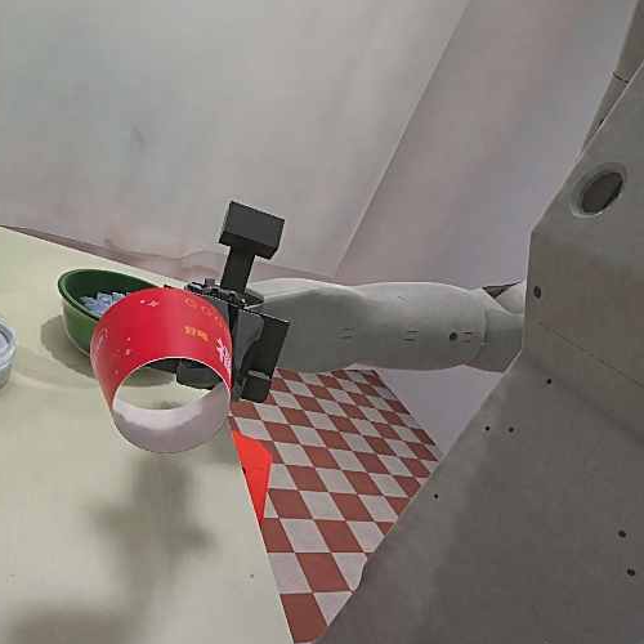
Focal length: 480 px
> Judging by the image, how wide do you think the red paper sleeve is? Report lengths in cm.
Best guess: 7.3cm.
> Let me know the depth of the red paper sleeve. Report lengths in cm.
Close to 23.8cm.
